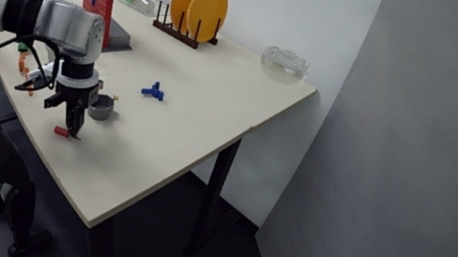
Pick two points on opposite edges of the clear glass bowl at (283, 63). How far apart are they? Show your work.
Physical size ≈ 15.5 cm
Edges: (258, 58), (307, 75)
Size in pixels = √((307 - 258)² + (75 - 58)²) = 52 px
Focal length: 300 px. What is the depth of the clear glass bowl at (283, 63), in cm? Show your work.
Depth = focal length · physical size / size in pixels = 300 · 15.5 / 52 = 89.4 cm
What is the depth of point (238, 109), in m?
0.70
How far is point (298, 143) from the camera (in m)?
1.04
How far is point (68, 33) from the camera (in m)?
0.32
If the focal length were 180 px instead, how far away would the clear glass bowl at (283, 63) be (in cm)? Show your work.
Depth = focal length · physical size / size in pixels = 180 · 15.5 / 52 = 53.7 cm
